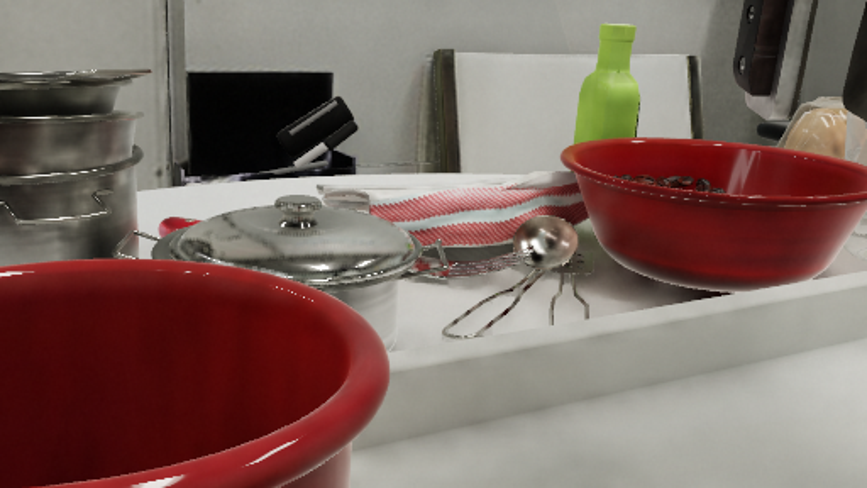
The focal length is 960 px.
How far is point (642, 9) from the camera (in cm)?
157.2
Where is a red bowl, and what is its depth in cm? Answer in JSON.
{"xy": [671, 238], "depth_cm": 44.1}
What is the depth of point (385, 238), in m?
0.35
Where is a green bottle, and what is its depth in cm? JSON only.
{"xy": [612, 90], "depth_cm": 57.0}
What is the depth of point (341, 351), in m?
0.15
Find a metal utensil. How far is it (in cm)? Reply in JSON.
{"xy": [563, 243], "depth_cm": 48.9}
